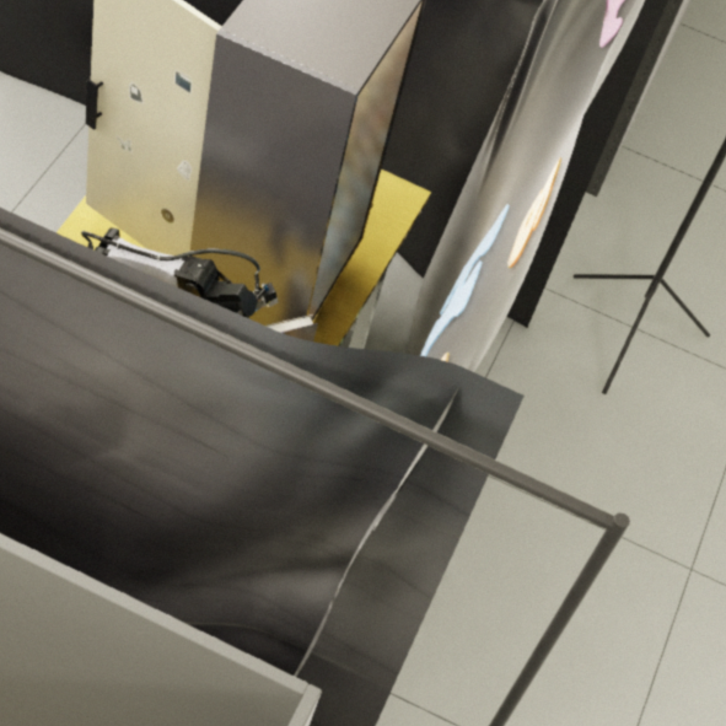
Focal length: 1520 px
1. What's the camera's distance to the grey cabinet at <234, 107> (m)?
~3.19m
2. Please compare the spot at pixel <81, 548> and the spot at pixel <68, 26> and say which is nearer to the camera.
The spot at pixel <81, 548>
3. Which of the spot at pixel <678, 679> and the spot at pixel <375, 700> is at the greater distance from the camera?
The spot at pixel <678, 679>
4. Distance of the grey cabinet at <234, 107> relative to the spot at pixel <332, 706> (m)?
~1.36m
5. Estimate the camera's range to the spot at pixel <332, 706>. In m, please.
~3.45m
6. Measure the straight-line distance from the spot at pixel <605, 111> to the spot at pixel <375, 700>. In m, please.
~1.81m
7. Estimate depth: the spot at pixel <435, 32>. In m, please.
~4.37m
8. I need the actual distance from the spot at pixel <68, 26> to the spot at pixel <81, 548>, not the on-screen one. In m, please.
~2.40m
